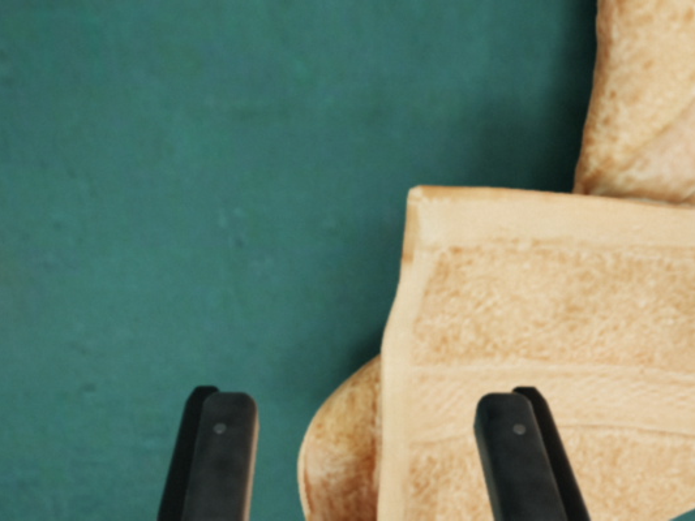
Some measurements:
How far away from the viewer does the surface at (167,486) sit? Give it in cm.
about 12.2 cm
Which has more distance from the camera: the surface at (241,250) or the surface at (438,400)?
the surface at (241,250)
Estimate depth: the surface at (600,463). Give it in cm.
about 25.6 cm
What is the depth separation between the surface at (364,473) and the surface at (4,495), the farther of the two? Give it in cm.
about 6.1 cm
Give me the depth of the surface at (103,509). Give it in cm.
about 34.8 cm
